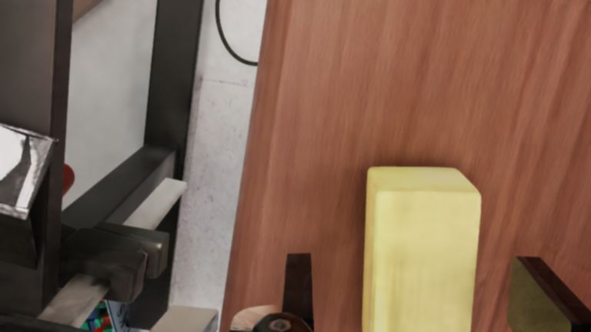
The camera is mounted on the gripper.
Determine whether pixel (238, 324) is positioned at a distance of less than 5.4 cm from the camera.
no
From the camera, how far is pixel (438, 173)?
17.5 cm
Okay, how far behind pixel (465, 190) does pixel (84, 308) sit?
9.5 cm
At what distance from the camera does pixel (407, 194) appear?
15.6 cm
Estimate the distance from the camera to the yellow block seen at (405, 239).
16.0 cm
